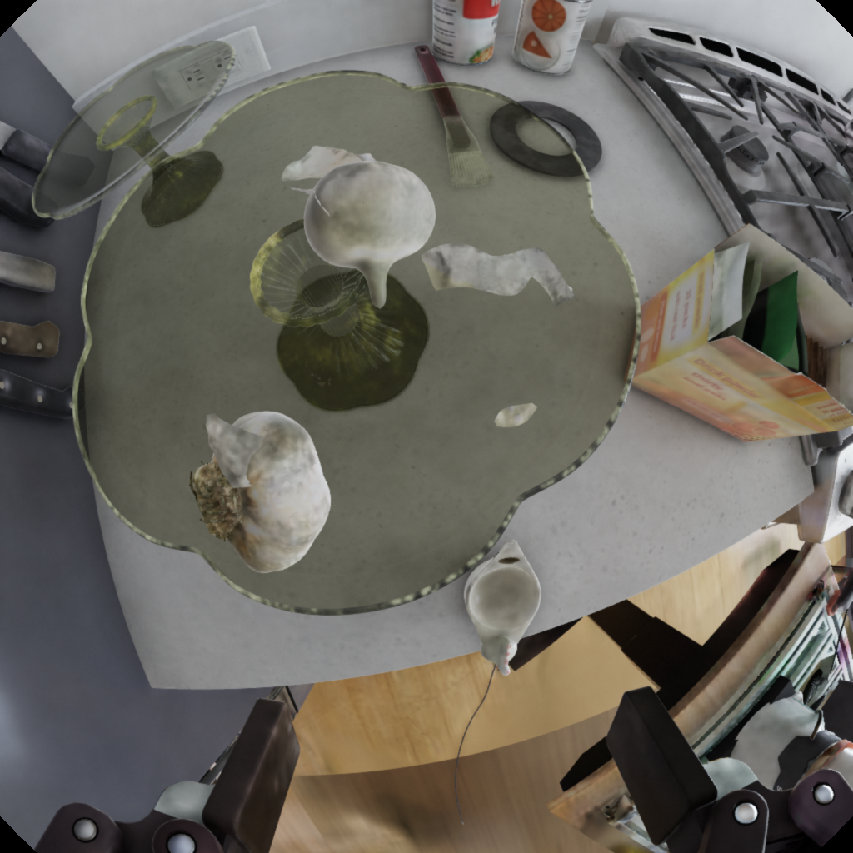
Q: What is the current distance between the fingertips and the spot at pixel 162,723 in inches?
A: 14.1 inches.
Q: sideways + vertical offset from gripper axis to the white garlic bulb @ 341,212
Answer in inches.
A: 1.5 inches to the left, then 5.4 inches up.
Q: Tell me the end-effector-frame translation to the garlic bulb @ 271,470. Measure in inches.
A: 2.2 inches to the left, then 2.1 inches up, then 1.6 inches forward.
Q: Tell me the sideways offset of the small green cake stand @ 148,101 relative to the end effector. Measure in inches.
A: 9.4 inches to the left.
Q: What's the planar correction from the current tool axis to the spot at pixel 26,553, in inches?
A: 11.8 inches to the left, then 1.4 inches down.
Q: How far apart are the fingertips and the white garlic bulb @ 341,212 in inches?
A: 6.1 inches.
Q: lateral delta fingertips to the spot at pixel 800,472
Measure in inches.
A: 14.1 inches to the right.
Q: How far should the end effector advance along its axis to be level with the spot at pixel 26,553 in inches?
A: 3.3 inches.
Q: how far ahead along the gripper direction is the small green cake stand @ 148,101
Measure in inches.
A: 6.2 inches.
